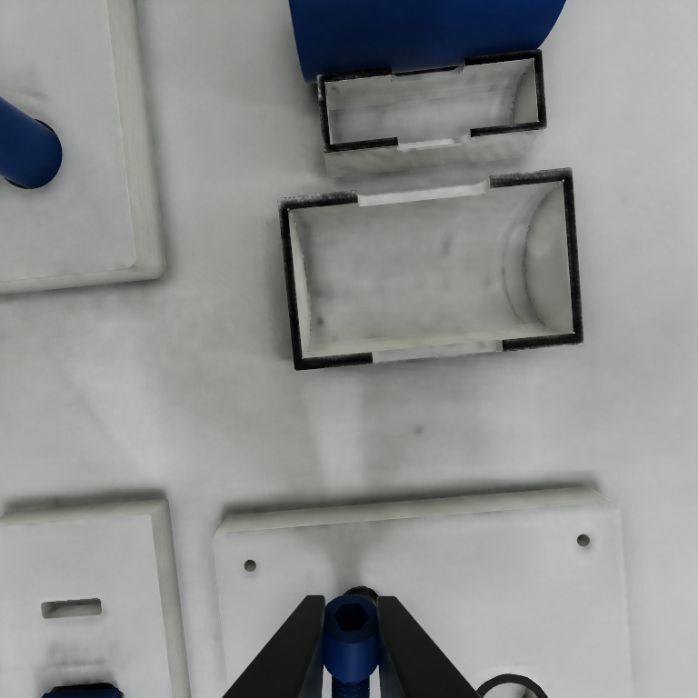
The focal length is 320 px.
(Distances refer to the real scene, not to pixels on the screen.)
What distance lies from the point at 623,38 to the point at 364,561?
6.31 inches

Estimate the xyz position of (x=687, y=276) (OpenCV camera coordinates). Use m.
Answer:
(0.096, -0.020, 0.091)

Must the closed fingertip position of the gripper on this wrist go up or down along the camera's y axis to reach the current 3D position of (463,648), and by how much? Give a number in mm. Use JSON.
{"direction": "down", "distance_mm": 21}

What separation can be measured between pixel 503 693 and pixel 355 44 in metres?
0.178

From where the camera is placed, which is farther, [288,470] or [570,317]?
[288,470]

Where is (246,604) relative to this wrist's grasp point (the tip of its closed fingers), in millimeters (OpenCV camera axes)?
(-27, 10, 18)

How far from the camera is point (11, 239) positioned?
8.2 cm

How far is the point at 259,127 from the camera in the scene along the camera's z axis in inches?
3.65

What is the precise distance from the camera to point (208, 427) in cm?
9.6

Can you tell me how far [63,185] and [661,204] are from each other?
0.524ft

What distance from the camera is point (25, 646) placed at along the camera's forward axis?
0.298 ft

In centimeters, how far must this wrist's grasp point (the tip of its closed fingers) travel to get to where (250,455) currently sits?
4.7

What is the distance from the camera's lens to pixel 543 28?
7.2 centimetres

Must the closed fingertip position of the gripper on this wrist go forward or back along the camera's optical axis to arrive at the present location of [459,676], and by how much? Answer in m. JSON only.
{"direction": "back", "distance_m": 0.024}

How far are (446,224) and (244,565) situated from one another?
10.7cm

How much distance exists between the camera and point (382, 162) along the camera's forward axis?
0.087m

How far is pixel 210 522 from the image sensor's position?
0.319 feet

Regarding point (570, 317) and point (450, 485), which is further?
point (450, 485)

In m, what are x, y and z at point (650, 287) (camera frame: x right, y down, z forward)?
(0.086, -0.017, 0.092)

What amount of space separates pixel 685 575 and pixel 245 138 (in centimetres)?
18.0

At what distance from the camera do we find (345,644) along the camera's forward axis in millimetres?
62

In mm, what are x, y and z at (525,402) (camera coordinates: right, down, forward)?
(51, 15, 94)

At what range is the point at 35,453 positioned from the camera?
0.098 metres

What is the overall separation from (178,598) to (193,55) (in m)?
0.159
